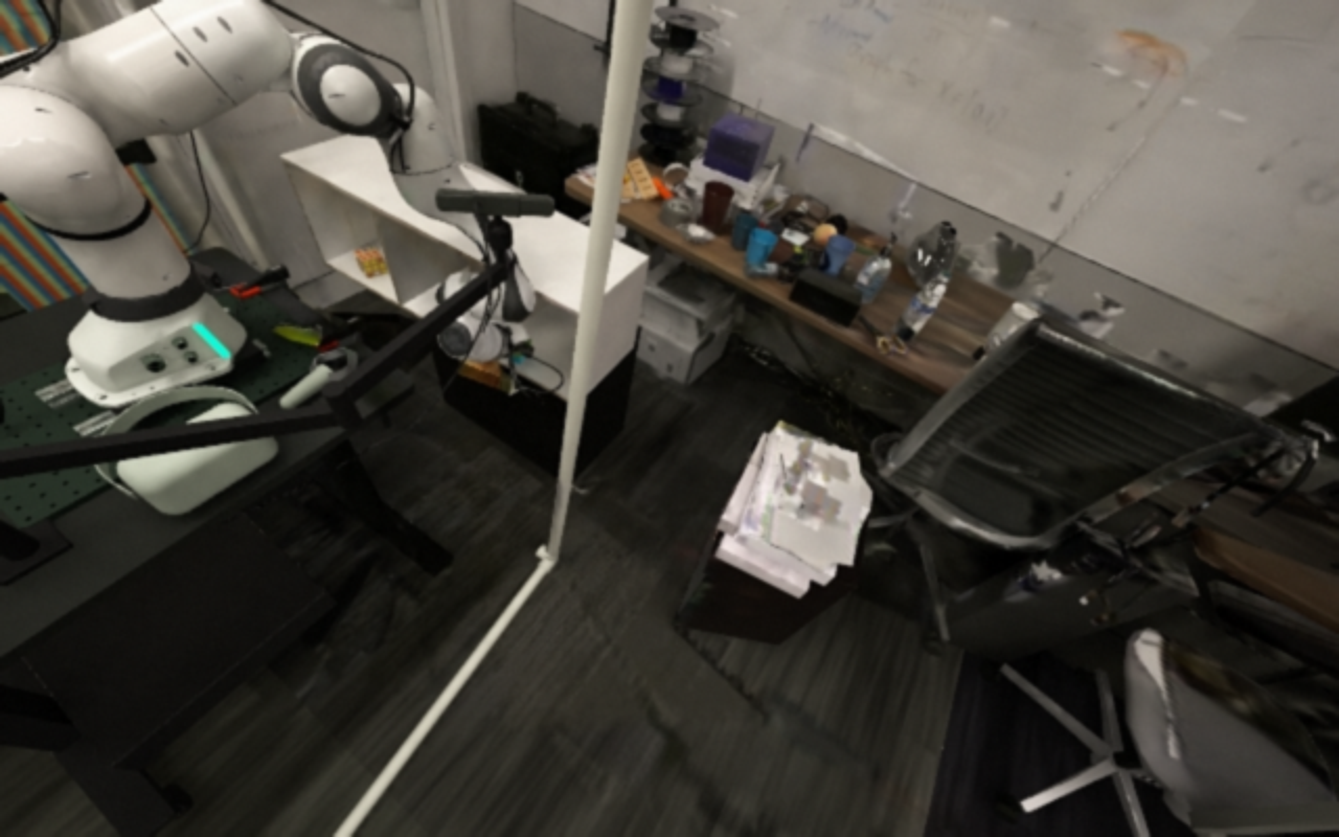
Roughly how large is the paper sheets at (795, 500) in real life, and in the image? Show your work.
Actual size ≈ 23.4 cm
Opposite edges: (757, 490), (863, 519)
Size in the image = sqrt((863 - 757)^2 + (519 - 490)^2) = 110 px
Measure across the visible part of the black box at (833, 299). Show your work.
Actual size ≈ 18.3 cm
Opposite edges: (795, 280), (857, 311)
Size in the image = sqrt((857 - 795)^2 + (311 - 280)^2) = 69 px
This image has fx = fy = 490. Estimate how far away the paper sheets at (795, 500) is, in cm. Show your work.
Depth = focal length * actual size / size in the image = 490 * 23.4 / 110 = 104.2 cm
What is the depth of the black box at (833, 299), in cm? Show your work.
Depth = focal length * actual size / size in the image = 490 * 18.3 / 69 = 130.0 cm
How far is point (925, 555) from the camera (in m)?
1.673
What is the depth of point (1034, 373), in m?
1.003
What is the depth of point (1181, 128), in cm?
120.1
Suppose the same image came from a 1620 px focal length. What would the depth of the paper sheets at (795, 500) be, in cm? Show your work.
Depth = focal length * actual size / size in the image = 1620 * 23.4 / 110 = 344.6 cm
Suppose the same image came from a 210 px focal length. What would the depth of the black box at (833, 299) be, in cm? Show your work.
Depth = focal length * actual size / size in the image = 210 * 18.3 / 69 = 55.7 cm
